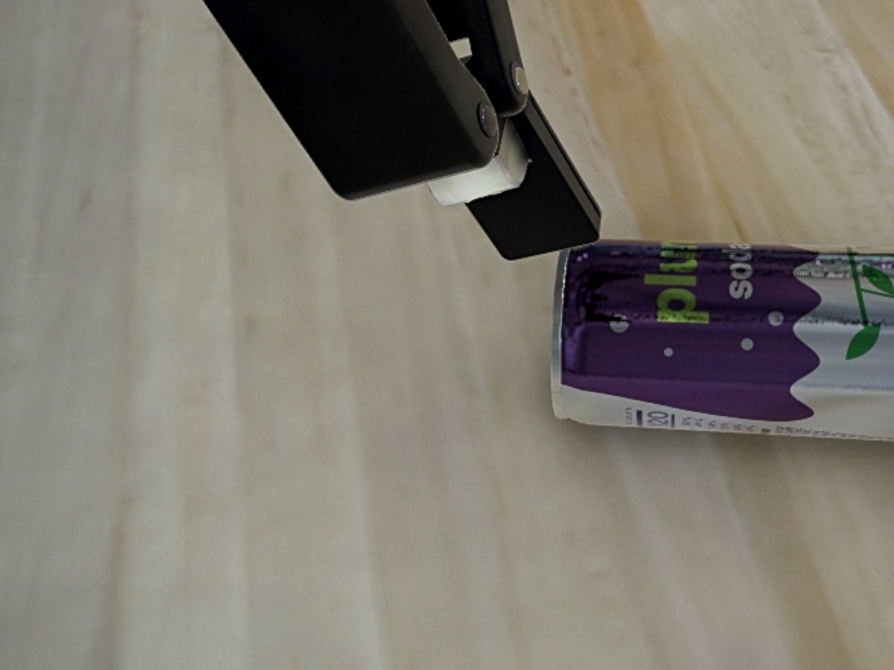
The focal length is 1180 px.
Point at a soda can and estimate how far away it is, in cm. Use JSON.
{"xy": [819, 363], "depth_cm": 30.0}
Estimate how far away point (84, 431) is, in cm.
36.1
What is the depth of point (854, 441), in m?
0.335
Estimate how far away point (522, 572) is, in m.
0.318
